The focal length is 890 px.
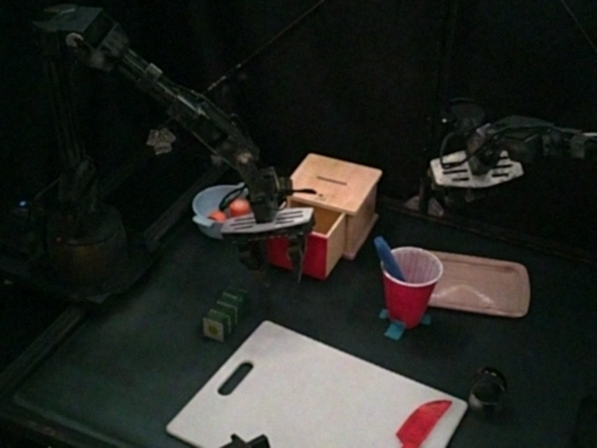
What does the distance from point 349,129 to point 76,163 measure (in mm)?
547

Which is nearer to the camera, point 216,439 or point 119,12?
point 216,439

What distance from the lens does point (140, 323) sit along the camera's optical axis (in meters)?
1.470

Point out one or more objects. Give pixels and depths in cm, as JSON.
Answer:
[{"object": "red container", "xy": [420, 279], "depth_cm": 148.4}, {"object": "red knife", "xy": [433, 413], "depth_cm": 131.1}, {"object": "blue utensil", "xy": [393, 273], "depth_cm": 142.8}, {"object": "wooden box", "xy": [350, 193], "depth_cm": 160.0}]

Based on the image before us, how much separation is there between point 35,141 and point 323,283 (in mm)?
572

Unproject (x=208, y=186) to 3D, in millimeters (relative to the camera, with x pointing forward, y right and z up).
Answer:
(1797, -182, 76)

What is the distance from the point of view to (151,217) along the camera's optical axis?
1714mm

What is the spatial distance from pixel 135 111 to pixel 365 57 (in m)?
0.508

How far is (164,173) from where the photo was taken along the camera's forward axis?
1.844 m

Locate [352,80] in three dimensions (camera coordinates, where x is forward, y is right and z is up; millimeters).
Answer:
(1657, 100, 266)

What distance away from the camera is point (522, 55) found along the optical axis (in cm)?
149.1

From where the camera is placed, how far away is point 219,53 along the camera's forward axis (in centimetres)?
175.2

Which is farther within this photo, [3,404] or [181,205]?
[181,205]

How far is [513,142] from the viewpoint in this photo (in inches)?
48.83

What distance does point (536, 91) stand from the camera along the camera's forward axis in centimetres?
151.4

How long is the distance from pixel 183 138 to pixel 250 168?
0.595 meters

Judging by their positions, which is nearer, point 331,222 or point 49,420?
point 49,420

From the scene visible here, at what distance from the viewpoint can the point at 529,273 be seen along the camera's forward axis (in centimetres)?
160.2
